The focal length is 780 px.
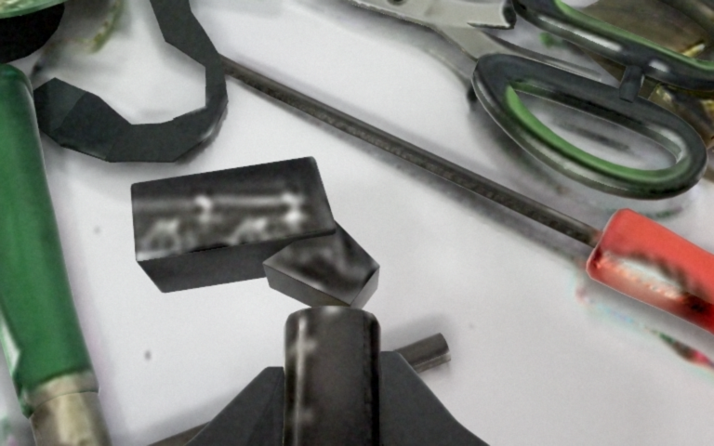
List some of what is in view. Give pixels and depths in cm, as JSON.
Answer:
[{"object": "black strap", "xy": [78, 107], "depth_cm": 23.8}, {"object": "red handled long screwdriver", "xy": [671, 277], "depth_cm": 20.4}]

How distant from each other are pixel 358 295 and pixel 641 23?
6.82 inches

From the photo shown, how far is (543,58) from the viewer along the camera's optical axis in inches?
9.61

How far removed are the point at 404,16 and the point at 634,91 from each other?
0.249ft

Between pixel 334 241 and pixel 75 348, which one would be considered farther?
pixel 75 348

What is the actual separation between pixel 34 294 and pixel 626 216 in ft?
0.515

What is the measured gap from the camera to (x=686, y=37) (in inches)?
9.77

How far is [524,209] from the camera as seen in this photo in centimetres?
22.3

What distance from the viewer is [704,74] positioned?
9.00 inches

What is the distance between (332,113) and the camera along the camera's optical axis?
0.239 metres

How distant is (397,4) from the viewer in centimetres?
25.5

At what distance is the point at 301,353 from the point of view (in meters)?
0.122

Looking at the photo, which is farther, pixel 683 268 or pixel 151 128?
pixel 151 128

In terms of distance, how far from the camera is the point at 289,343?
125 millimetres

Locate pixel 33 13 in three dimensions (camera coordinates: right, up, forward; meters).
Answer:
(-0.102, 0.066, 0.244)

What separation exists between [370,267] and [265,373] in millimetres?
24

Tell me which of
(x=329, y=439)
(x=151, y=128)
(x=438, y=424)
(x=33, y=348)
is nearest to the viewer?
(x=438, y=424)

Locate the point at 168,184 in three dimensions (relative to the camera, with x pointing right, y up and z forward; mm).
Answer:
(-31, 6, 129)
